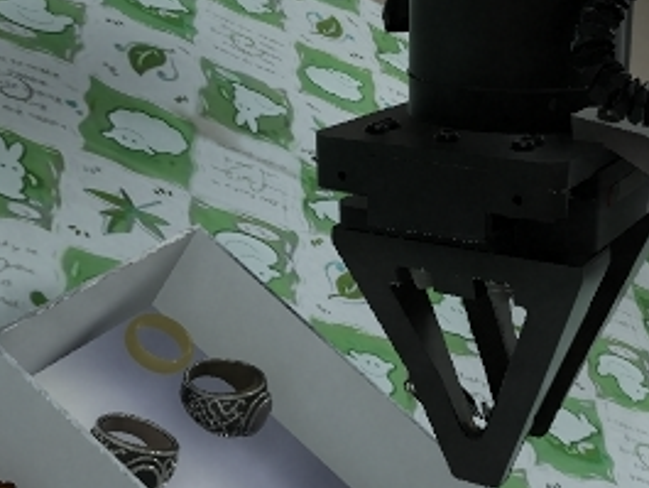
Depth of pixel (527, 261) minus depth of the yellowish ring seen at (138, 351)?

approx. -103 millimeters

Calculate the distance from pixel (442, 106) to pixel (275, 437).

approx. 145 millimeters

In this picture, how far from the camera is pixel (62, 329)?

approx. 340 millimeters

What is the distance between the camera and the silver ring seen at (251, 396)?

approx. 365 millimeters

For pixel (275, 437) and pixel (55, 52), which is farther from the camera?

pixel (55, 52)

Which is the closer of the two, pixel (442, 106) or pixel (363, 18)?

pixel (442, 106)

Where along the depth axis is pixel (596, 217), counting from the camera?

approx. 266 millimeters

